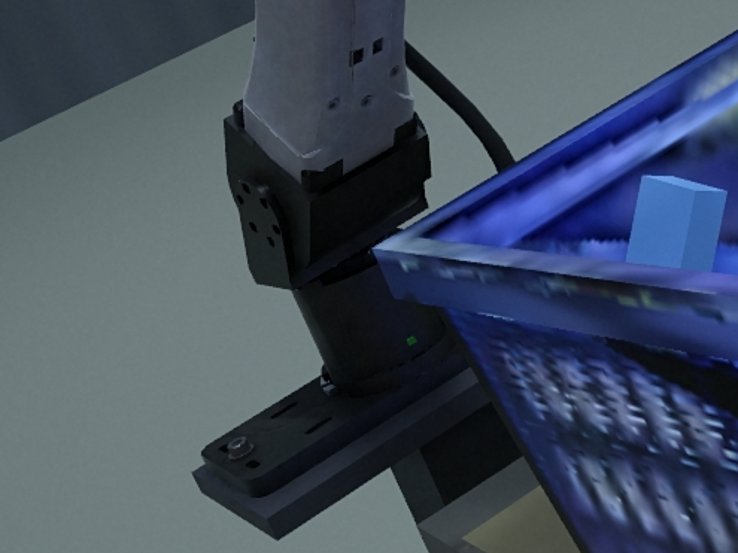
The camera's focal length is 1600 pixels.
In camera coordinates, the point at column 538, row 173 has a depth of 56.4 cm.
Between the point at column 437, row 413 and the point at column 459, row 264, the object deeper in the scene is the point at column 437, row 413.
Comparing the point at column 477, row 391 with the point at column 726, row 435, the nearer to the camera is the point at column 726, row 435.
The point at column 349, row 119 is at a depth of 67.0 cm.
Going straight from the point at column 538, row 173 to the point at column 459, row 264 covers 7.5 cm.
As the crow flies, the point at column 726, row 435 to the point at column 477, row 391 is 30.8 cm.
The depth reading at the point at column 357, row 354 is 75.7 cm.
